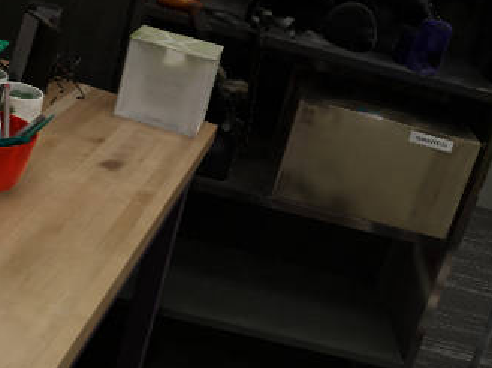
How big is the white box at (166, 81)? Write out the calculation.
Actual size: about 18.0 cm
Edges: (155, 125), (179, 34)
Size in pixels = sqrt((179 - 155)^2 + (125 - 34)^2) = 94 px
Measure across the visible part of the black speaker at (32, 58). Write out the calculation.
Actual size: about 11.7 cm
Edges: (25, 83), (44, 18)
Size in pixels = sqrt((44 - 25)^2 + (83 - 18)^2) = 68 px
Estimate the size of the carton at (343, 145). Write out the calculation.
Actual size: about 50.6 cm
Edges: (275, 127), (467, 178)
Size in pixels = sqrt((467 - 275)^2 + (178 - 127)^2) = 199 px
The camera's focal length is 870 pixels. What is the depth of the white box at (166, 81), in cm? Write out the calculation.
Distance = focal length * actual size / size in pixels = 870 * 18.0 / 94 = 166.6 cm
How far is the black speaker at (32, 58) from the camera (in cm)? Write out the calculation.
Distance = focal length * actual size / size in pixels = 870 * 11.7 / 68 = 149.7 cm
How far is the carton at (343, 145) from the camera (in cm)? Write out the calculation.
Distance = focal length * actual size / size in pixels = 870 * 50.6 / 199 = 221.2 cm
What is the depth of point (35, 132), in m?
1.214
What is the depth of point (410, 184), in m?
2.110
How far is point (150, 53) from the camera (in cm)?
157.1
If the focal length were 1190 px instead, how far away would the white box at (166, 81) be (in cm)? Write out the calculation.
Distance = focal length * actual size / size in pixels = 1190 * 18.0 / 94 = 227.9 cm
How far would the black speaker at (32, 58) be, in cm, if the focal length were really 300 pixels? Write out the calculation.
Distance = focal length * actual size / size in pixels = 300 * 11.7 / 68 = 51.6 cm
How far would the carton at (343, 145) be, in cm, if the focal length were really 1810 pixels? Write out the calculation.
Distance = focal length * actual size / size in pixels = 1810 * 50.6 / 199 = 460.2 cm
